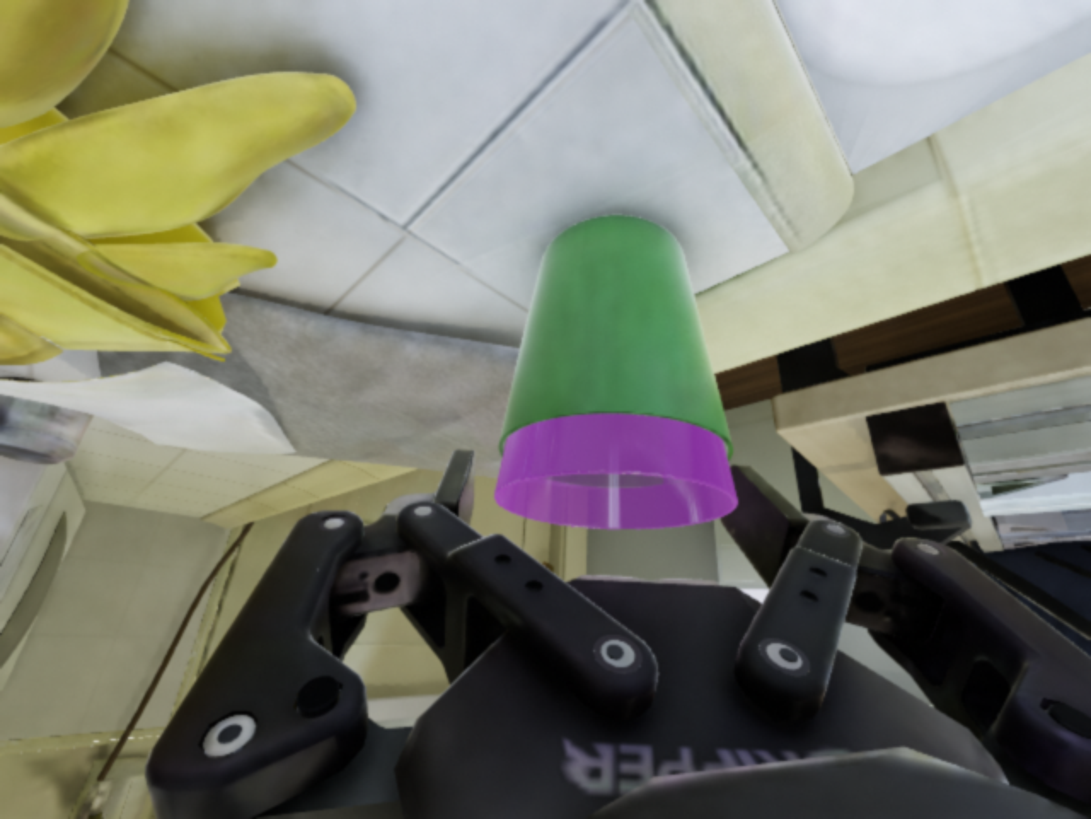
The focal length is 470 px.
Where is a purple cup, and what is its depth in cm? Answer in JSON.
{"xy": [643, 461], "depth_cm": 11.9}
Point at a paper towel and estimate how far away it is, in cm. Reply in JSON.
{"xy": [169, 413], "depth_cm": 27.3}
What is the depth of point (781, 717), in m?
0.066
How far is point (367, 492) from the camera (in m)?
1.175
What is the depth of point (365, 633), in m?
1.087
